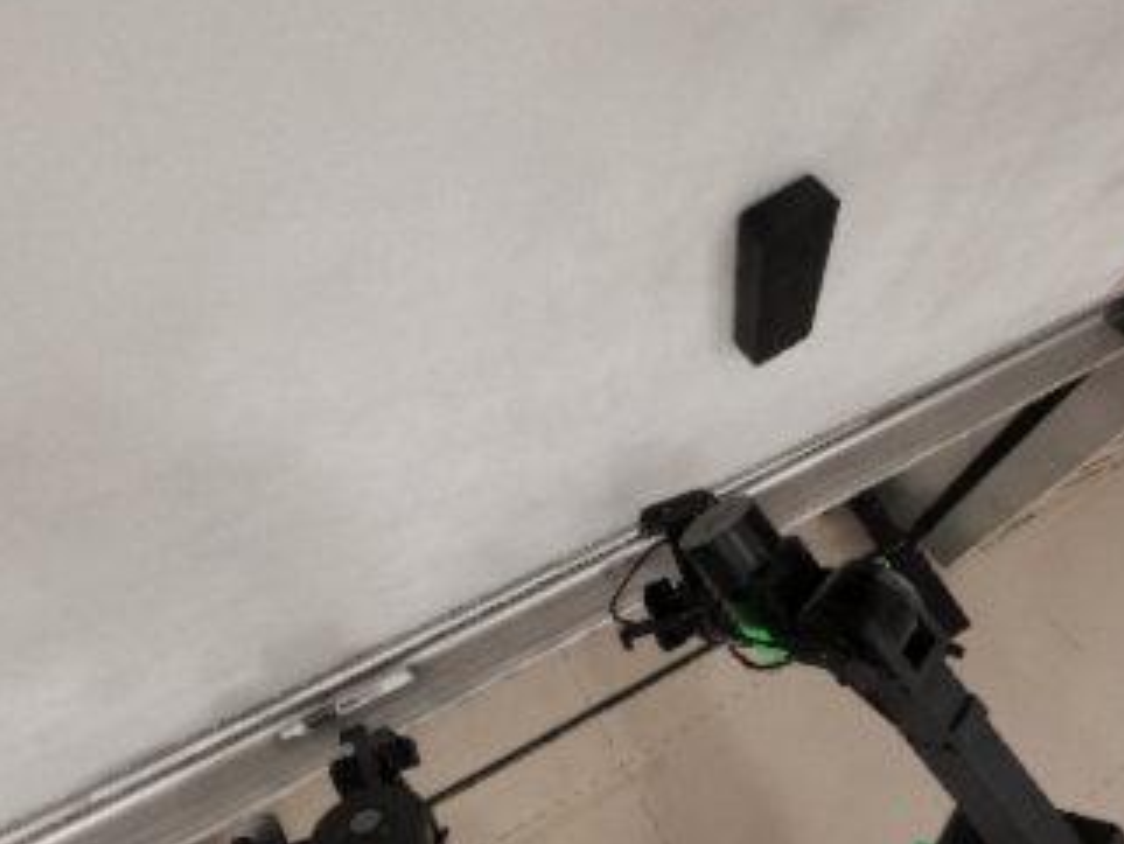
### Actual length of the eraser, please. Answer in millimeters. Leave out the unit.
124

### How far away does the eraser sit from the point where this was shot (millimeters)? Leave out the unit.
337

